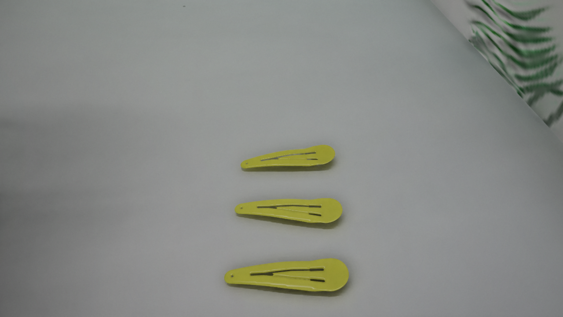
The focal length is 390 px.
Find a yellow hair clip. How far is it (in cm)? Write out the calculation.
Location: (331, 275)
Edge pixels: (225, 274), (348, 274)
Size in the image = 348 - 225 = 123 px
Physical size ~ 4.5 cm
Distance from the camera = focal length * physical size / size in the image = 390 * 4.5 / 123 = 14.3 cm
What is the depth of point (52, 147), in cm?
19.3
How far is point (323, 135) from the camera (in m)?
0.203
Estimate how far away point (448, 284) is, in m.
0.144
